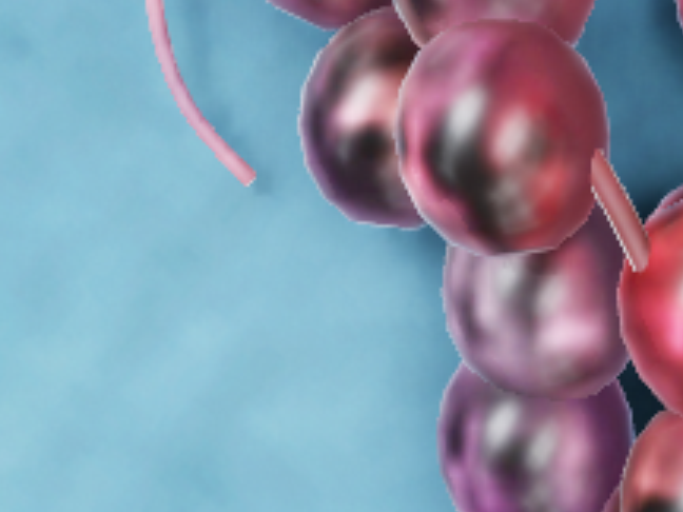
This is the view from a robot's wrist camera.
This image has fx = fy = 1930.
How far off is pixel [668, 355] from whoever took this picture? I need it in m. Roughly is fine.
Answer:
About 0.16 m.
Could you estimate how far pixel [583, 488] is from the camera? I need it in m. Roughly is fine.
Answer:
About 0.17 m.
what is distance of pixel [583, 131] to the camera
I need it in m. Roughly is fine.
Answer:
About 0.16 m.
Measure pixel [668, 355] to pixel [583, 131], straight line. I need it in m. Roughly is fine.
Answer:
About 0.02 m.
